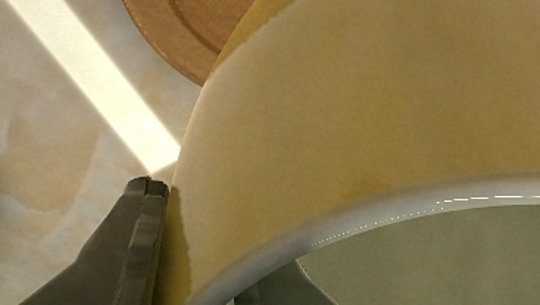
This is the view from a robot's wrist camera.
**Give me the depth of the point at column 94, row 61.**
Around 255 mm.

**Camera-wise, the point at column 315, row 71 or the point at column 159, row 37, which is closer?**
The point at column 315, row 71 is in front.

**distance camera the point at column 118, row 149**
271 mm, roughly.

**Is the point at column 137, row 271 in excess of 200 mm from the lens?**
no

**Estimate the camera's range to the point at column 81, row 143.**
I'd estimate 270 mm.

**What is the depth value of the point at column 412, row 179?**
Roughly 88 mm from the viewpoint.

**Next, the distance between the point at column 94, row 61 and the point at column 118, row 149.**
About 29 mm, straight-line.

